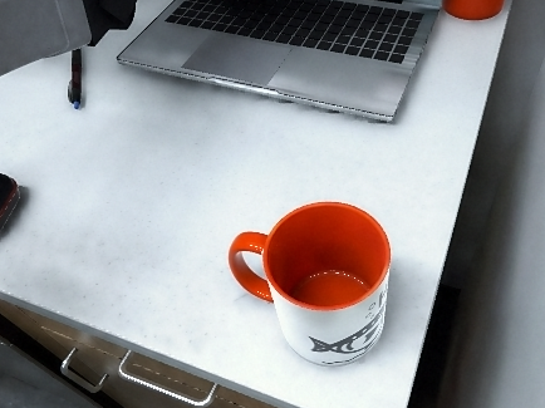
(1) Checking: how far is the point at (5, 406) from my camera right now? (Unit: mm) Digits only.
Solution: 1303
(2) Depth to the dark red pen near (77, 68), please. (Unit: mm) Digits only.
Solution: 629
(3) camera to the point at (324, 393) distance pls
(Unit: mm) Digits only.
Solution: 350
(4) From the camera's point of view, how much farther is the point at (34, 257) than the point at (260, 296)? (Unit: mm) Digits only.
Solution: 75
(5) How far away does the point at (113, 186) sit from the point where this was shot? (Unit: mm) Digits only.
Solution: 509
